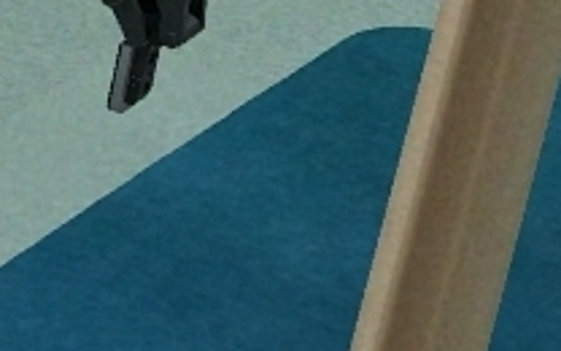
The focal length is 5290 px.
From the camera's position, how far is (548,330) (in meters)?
3.107

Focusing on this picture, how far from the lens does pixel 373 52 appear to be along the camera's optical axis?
3420 millimetres

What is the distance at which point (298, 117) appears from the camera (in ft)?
10.828

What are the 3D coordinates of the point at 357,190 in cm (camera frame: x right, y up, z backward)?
(4.7, -0.9, -322.3)

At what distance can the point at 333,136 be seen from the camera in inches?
129.39

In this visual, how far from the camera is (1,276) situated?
300.7cm

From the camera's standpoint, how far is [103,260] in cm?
305.6

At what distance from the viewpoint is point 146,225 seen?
3.111 meters

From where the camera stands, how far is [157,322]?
3000mm

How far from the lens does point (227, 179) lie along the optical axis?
3194 millimetres
